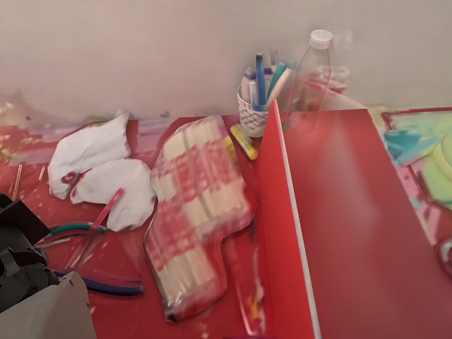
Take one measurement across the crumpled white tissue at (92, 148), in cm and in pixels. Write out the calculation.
True span ≈ 16.5 cm
Edge pixels: (48, 178), (126, 127)
Apparent span = √((126 - 48)² + (178 - 127)²) = 93 px
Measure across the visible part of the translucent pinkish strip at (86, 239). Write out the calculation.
True span ≈ 14.7 cm
Edge pixels: (68, 269), (121, 187)
Apparent span = √((121 - 68)² + (269 - 187)²) = 98 px
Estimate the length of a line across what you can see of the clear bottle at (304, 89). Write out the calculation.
True span ≈ 5.7 cm
Edge pixels: (292, 87), (324, 93)
Apparent span = √((324 - 292)² + (93 - 87)²) = 33 px
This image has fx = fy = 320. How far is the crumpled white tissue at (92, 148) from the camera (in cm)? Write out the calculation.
Depth = focal length × true span / apparent span = 320 × 16.5 / 93 = 56.8 cm
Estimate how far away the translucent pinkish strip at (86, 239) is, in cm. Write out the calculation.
Depth = focal length × true span / apparent span = 320 × 14.7 / 98 = 48.0 cm
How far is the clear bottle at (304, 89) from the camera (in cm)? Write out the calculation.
Depth = focal length × true span / apparent span = 320 × 5.7 / 33 = 55.3 cm
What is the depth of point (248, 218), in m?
0.49
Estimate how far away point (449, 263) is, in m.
0.46
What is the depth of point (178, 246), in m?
0.47
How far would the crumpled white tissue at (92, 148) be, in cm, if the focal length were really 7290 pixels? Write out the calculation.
Depth = focal length × true span / apparent span = 7290 × 16.5 / 93 = 1293.4 cm
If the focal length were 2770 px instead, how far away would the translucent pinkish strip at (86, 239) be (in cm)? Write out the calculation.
Depth = focal length × true span / apparent span = 2770 × 14.7 / 98 = 415.5 cm
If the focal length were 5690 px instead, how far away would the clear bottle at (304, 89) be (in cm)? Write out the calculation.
Depth = focal length × true span / apparent span = 5690 × 5.7 / 33 = 982.8 cm
